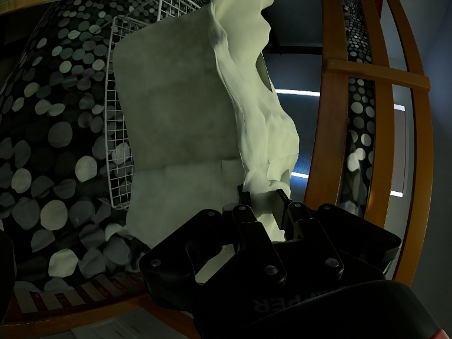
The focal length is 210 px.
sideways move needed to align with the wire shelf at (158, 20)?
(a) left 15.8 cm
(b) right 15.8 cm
(a) left 15.8 cm

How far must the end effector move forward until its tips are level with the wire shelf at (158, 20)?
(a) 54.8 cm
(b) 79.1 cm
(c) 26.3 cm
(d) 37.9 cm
(c) 26.3 cm

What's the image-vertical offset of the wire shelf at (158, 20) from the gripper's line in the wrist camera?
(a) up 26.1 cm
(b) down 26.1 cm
(a) up 26.1 cm

